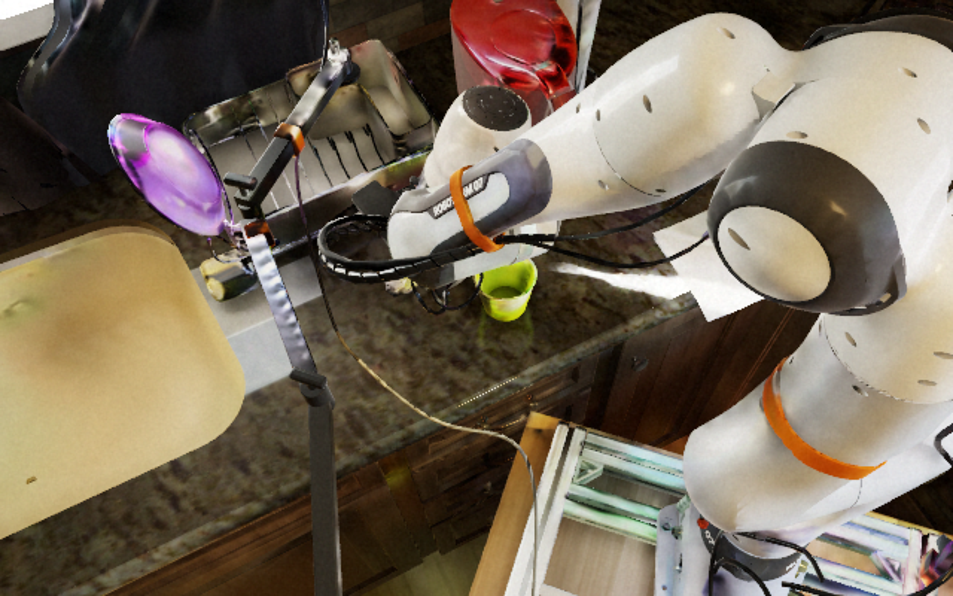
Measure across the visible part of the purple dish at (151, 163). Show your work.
Real size ≈ 18.2 cm
Edges: (114, 117), (224, 227)
Apparent size = √((224 - 114)² + (227 - 117)²) = 156 px
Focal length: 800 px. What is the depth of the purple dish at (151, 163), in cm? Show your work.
Depth = focal length × real size / apparent size = 800 × 18.2 / 156 = 93.3 cm
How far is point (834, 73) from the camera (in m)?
0.474
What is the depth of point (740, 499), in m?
0.661
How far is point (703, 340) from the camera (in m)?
1.323
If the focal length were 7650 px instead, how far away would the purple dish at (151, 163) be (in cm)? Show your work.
Depth = focal length × real size / apparent size = 7650 × 18.2 / 156 = 892.5 cm
